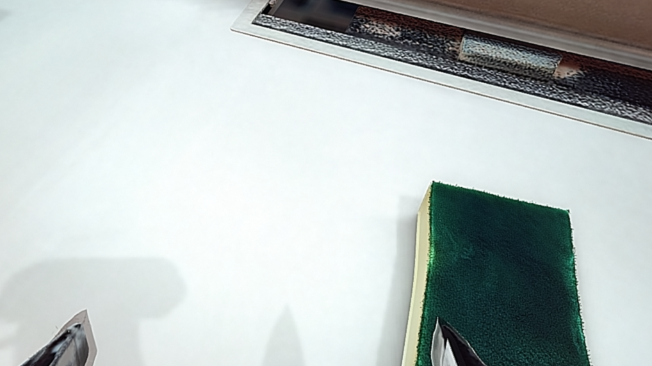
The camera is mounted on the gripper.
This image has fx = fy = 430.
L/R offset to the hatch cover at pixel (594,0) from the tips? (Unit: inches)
Right: 9.5 in.
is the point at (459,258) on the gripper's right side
Yes.
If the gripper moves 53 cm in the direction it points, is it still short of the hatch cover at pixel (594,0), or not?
No.
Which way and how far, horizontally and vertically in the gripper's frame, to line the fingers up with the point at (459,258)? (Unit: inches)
Right: 3.3 in, then down: 1.5 in.
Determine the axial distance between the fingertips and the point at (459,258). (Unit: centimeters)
About 8.6 cm.
